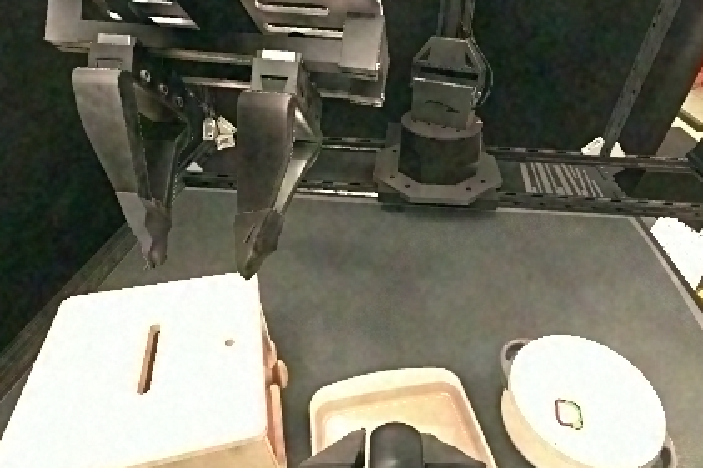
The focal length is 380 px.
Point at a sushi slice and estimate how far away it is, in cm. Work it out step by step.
Position in the image: (568, 428)
Edges: (566, 395), (566, 444)
Size in pixels = 444 - 395 = 49 px
True size ≈ 4.2 cm
Depth = focal length · true size / size in pixels = 380 · 4.2 / 49 = 32.6 cm
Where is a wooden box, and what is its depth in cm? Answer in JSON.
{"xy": [127, 427], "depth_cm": 22.8}
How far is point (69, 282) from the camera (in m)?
0.44
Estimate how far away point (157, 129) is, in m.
0.20
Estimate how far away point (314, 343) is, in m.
0.41
